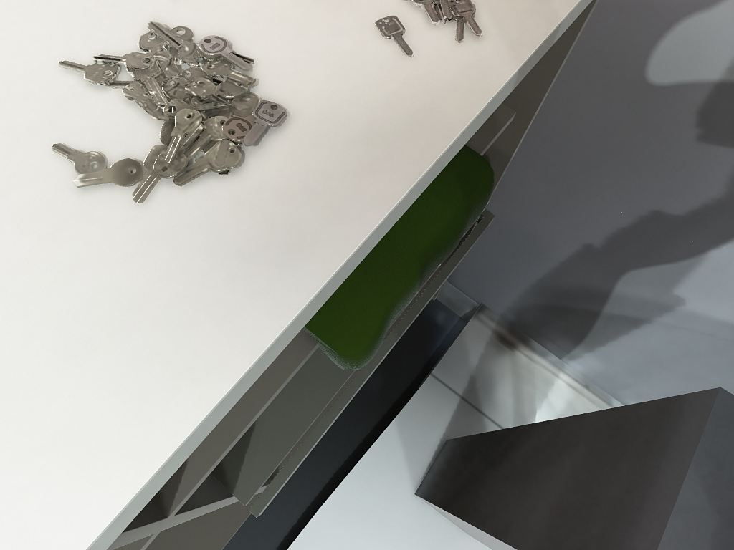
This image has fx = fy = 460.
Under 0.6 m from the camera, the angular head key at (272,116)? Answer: Yes
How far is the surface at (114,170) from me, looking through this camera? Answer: 0.318 m
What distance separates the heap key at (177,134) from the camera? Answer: 0.326 m
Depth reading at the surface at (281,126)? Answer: 0.342 m
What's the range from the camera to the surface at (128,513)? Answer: 0.257 m
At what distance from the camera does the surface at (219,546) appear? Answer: 1.046 m
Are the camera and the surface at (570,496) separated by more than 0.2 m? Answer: Yes
